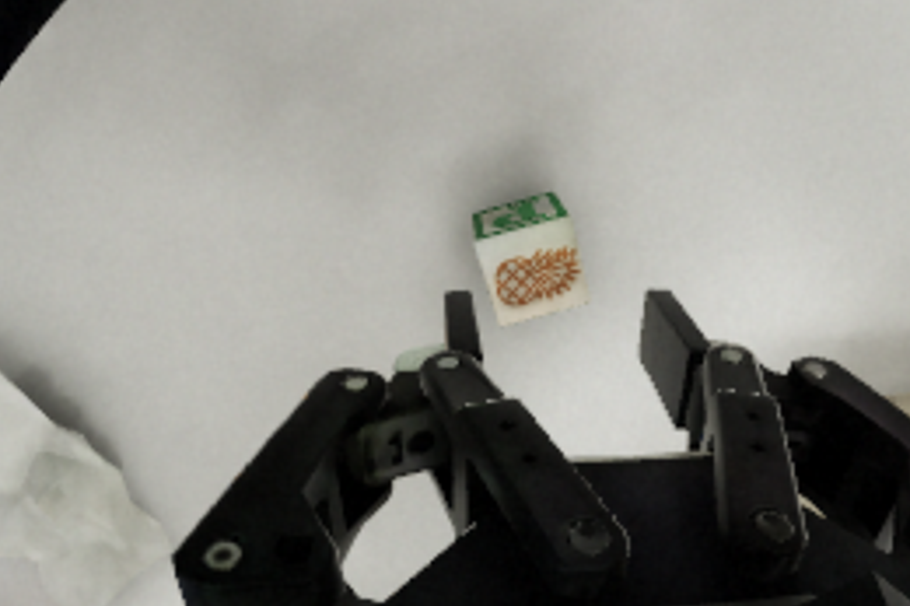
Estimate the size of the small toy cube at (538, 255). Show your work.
Actual size ≈ 2.9 cm
Opposite edges: (483, 271), (576, 245)
Size in the image = √((576 - 483)² + (271 - 245)²) = 97 px
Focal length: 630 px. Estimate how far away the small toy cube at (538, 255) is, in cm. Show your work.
Distance from the camera = focal length · actual size / size in the image = 630 · 2.9 / 97 = 18.8 cm
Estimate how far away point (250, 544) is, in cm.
8.1
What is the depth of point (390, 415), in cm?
11.9
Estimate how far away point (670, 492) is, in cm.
9.2
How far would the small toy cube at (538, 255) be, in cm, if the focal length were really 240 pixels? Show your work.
Distance from the camera = focal length · actual size / size in the image = 240 · 2.9 / 97 = 7.2 cm
